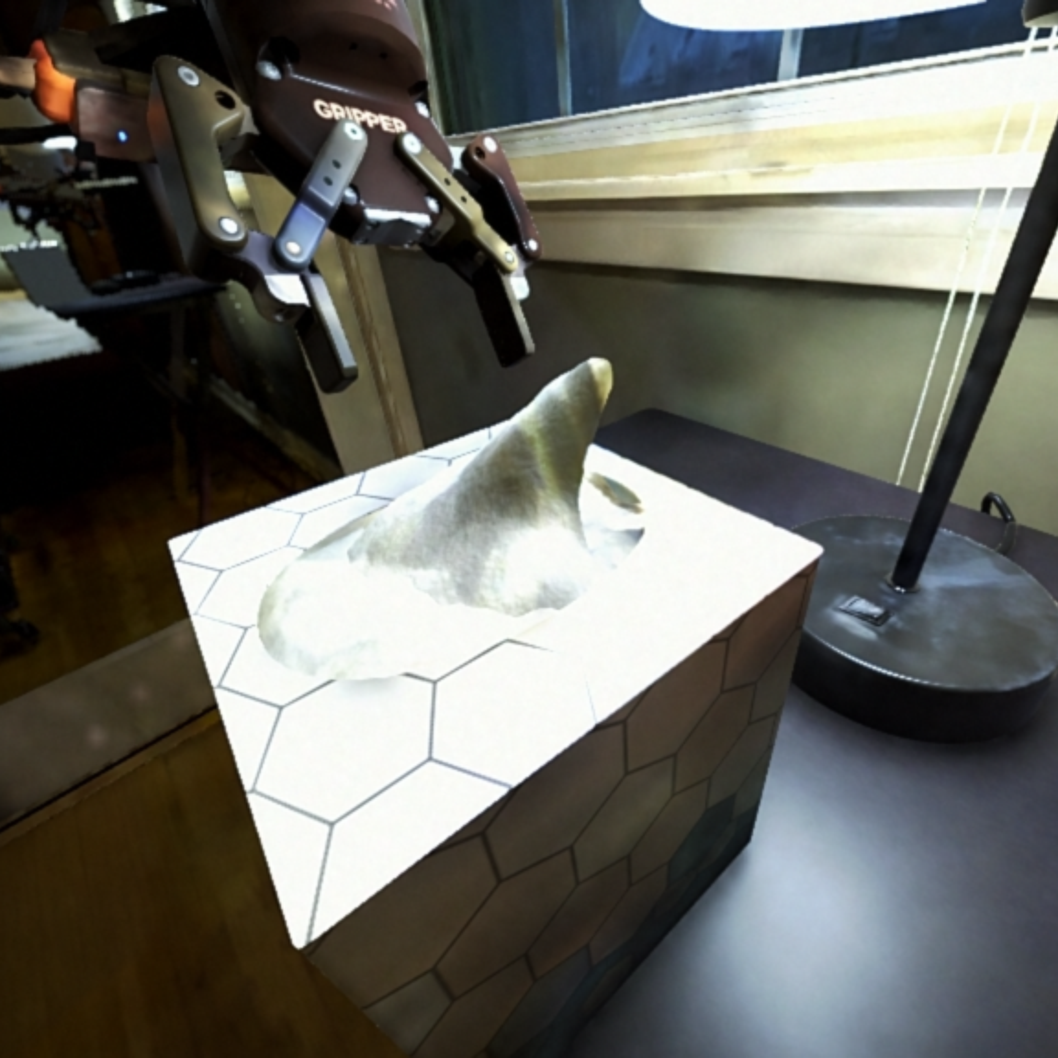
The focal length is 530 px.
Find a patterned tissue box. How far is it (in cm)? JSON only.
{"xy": [478, 810], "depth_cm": 7.0}
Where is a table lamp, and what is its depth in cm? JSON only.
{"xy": [943, 664], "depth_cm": 20.1}
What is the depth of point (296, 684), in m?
0.09
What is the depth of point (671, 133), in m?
0.52
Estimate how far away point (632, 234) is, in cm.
53.5
